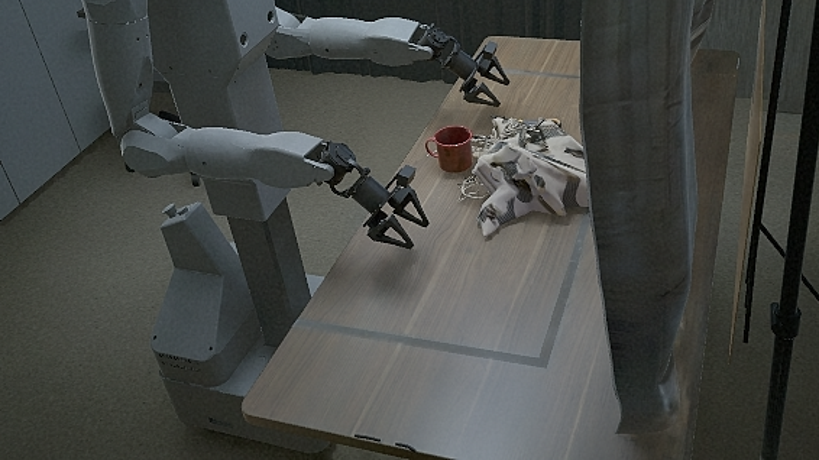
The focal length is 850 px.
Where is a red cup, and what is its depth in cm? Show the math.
Pixel: (450, 161)
Endpoints: (449, 126), (449, 172)
Size in pixels = 172 - 126 = 46 px
Physical size ≈ 11.2 cm
Depth = focal length * physical size / size in pixels = 850 * 11.2 / 46 = 207.0 cm
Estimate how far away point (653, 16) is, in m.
0.93
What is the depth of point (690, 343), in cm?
149.0
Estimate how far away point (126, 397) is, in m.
2.68
